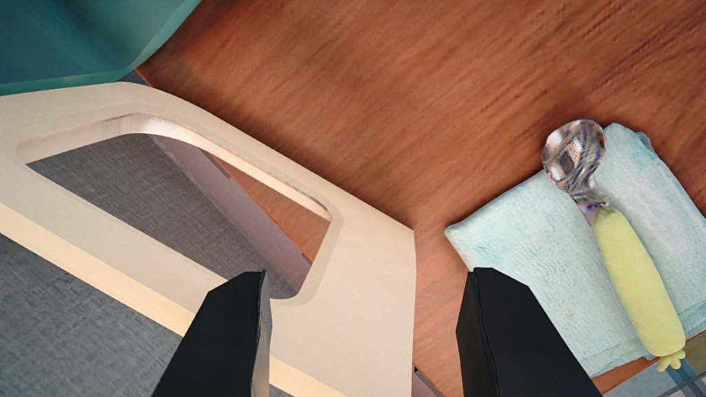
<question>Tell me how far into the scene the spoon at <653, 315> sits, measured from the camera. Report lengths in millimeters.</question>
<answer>266 mm</answer>
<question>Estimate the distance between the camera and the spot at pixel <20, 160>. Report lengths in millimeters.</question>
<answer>159 mm</answer>
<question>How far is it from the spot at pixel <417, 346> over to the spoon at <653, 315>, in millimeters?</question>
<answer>123 mm</answer>
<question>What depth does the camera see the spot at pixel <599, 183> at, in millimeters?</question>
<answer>266 mm</answer>
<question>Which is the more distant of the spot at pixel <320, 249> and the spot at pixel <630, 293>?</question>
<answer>the spot at pixel <630, 293></answer>
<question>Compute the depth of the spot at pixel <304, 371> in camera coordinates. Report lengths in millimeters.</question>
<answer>140 mm</answer>
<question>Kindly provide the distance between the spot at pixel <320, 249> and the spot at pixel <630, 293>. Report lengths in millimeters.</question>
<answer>160 mm</answer>
